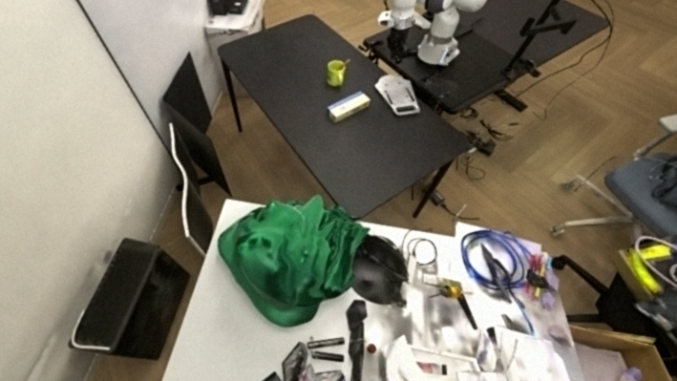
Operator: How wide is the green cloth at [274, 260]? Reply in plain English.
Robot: 0.44 m
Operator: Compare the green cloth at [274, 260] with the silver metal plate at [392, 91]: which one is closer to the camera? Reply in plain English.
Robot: Closer: the green cloth
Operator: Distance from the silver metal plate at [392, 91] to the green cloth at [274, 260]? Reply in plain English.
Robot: My estimate is 1.06 m.
